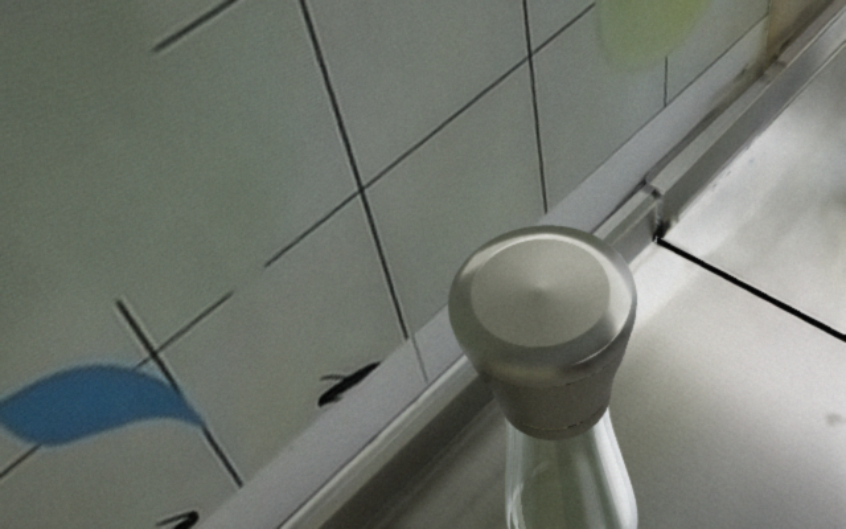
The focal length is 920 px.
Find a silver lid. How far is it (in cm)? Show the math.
Location: (545, 322)
Edges: (448, 306), (636, 306)
Apparent size = 636 - 448 = 188 px
Real size ≈ 6.3 cm
Distance = focal length * real size / apparent size = 920 * 6.3 / 188 = 30.8 cm
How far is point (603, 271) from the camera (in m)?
0.31
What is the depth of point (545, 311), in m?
0.30
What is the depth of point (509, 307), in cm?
30.9
